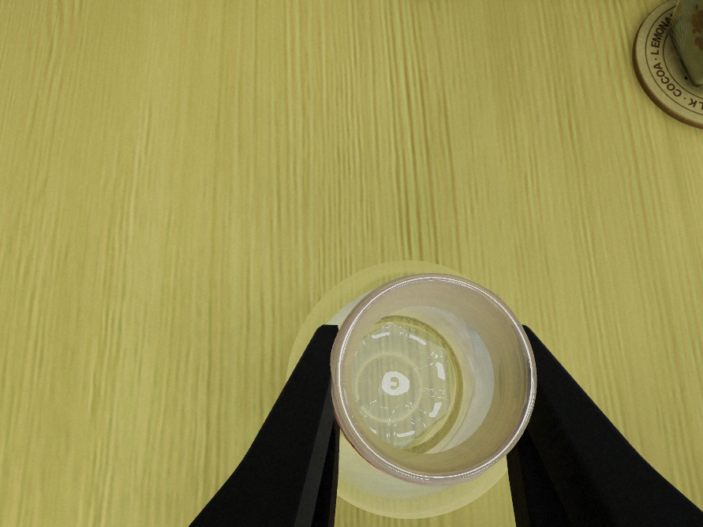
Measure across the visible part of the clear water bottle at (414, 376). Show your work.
Actual size ≈ 5.0 cm
Endpoints: (366, 268), (471, 501)
Apparent size = sqrt((471 - 366)^2 + (501 - 268)^2) = 256 px
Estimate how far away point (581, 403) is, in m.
0.073
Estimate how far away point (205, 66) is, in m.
0.359
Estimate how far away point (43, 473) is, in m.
0.292
